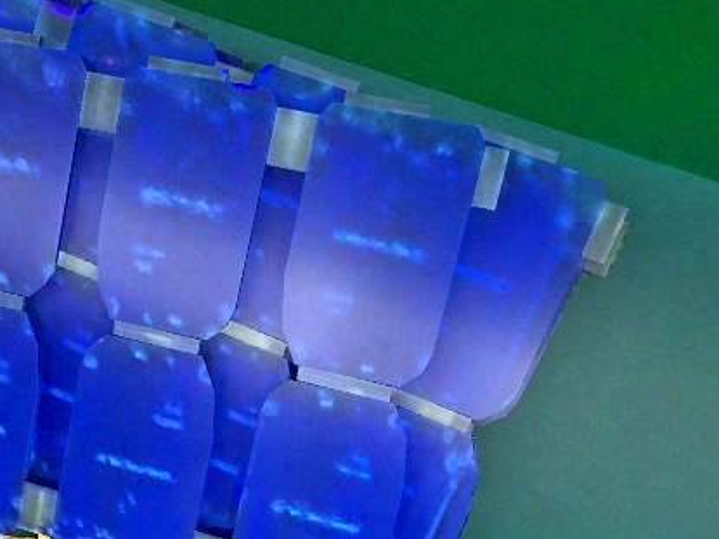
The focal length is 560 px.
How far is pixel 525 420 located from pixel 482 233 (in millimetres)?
77

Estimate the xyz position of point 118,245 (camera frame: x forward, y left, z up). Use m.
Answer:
(0.118, 0.053, 0.005)

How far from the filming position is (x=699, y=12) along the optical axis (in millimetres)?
164

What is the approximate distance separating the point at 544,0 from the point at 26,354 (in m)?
0.164

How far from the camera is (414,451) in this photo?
11.8 centimetres

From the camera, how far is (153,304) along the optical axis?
11.8 centimetres

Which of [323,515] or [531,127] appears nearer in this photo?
[323,515]

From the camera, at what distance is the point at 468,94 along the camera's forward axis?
16.9cm

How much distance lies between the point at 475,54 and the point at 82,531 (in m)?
0.163

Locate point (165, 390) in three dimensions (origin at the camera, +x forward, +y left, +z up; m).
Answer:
(0.118, 0.043, -0.027)

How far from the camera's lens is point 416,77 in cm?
17.0

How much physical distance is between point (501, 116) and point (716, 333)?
8.6 cm

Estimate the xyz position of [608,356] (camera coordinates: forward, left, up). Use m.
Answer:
(0.166, -0.072, -0.026)

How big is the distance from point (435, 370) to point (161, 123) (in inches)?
3.05

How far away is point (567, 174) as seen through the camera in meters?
0.115

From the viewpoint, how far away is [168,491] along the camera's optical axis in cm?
11.8

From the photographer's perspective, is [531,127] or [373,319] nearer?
[373,319]

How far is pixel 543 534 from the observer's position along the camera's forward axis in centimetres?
16.7

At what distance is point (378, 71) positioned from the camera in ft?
0.559

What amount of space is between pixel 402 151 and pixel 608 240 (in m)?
0.044
